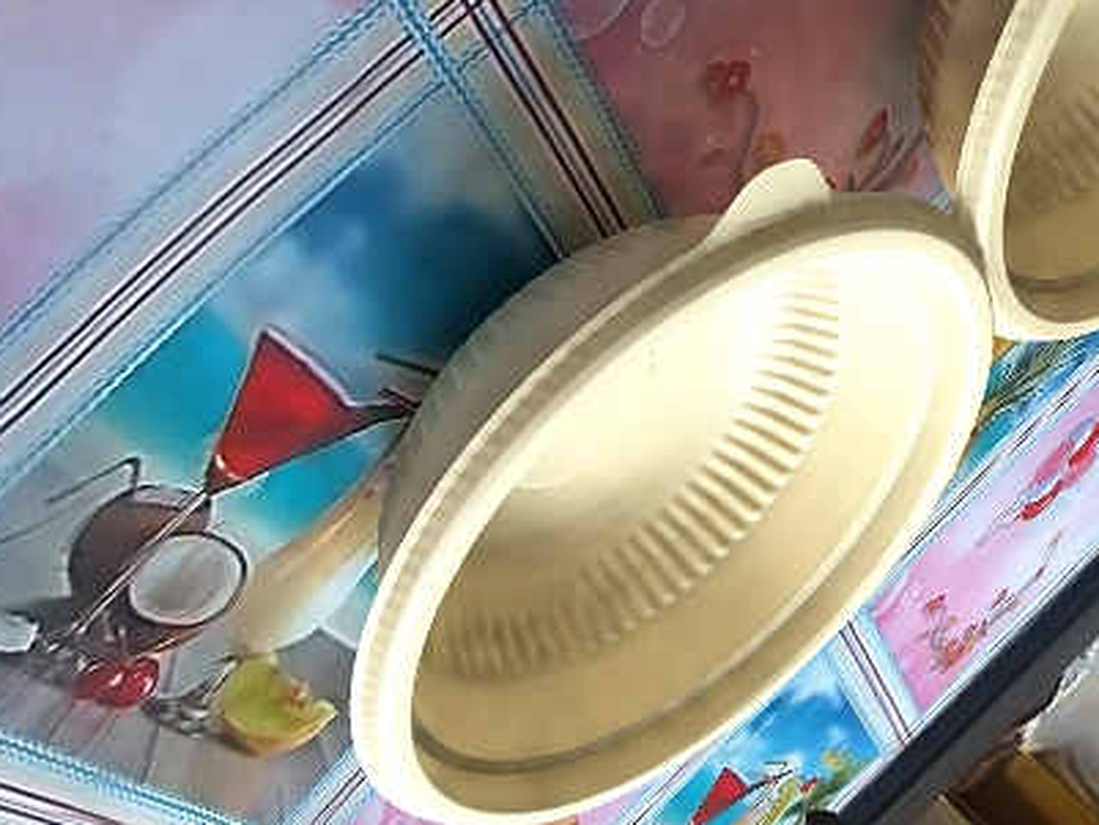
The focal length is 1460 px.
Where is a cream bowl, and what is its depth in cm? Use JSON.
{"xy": [596, 541], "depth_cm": 33.6}
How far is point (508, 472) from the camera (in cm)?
21.9
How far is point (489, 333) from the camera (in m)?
0.25
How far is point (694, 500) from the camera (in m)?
0.34
